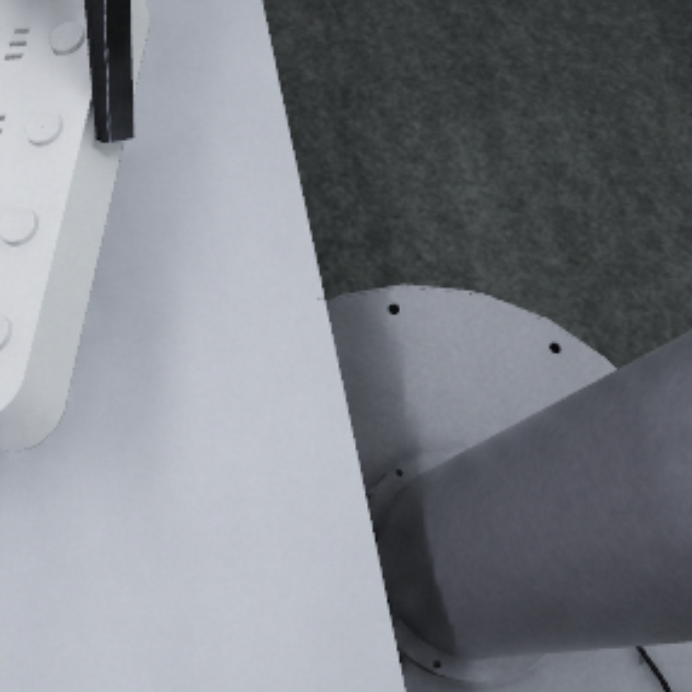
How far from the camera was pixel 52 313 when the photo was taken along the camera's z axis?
1.077 ft

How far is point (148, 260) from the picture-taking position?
1.506ft

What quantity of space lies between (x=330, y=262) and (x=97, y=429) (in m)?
0.834

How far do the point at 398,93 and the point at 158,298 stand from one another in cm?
98.0

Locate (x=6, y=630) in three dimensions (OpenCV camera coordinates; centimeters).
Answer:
(-13.8, 11.5, 38.4)

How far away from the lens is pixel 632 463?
509 mm

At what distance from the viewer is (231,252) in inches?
18.70

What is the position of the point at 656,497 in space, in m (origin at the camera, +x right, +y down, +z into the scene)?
(0.145, 0.072, 0.494)

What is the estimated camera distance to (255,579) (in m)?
0.426

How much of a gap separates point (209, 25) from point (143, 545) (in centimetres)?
27.6

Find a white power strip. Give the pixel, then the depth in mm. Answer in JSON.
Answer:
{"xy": [44, 173], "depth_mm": 344}

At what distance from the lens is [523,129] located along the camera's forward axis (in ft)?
4.636

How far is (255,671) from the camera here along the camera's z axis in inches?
16.24

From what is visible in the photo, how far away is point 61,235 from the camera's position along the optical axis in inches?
13.15

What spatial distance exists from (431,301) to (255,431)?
0.507m
